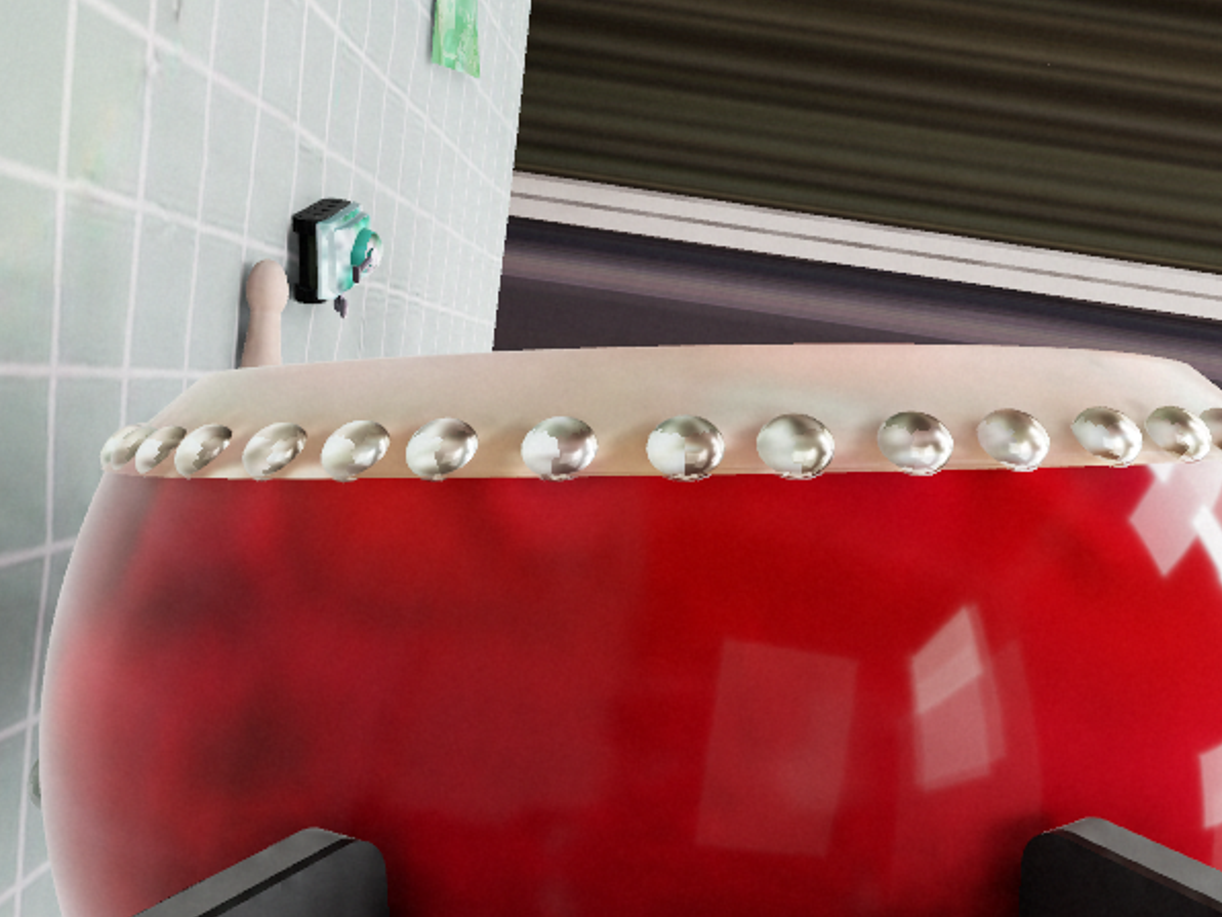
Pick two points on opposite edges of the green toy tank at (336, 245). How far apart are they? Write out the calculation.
Physical size: about 4.4 cm
Edge pixels: (335, 199), (338, 311)
Size in pixels = sqrt((338 - 335)^2 + (311 - 199)^2) = 112 px
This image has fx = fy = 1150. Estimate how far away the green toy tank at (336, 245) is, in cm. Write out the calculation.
Depth = focal length * physical size / size in pixels = 1150 * 4.4 / 112 = 45.2 cm
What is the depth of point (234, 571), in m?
0.136
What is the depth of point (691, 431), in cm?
12.4
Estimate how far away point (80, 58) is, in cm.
28.5
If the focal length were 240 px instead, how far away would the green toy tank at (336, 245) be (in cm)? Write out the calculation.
Depth = focal length * physical size / size in pixels = 240 * 4.4 / 112 = 9.4 cm
